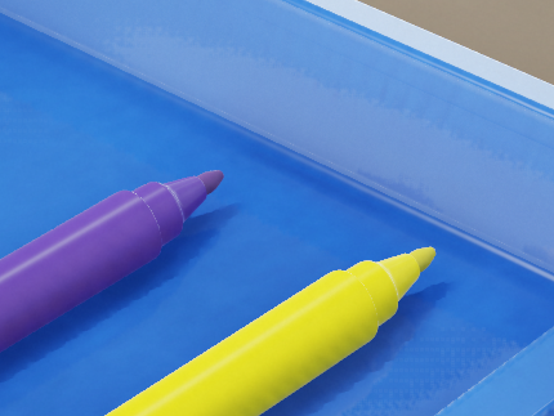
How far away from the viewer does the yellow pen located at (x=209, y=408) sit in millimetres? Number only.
530
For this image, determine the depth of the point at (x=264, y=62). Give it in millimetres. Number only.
632
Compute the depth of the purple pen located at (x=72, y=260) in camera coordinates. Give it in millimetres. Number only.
567
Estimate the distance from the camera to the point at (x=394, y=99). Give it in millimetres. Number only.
613
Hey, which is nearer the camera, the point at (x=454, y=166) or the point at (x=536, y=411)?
point at (x=536, y=411)
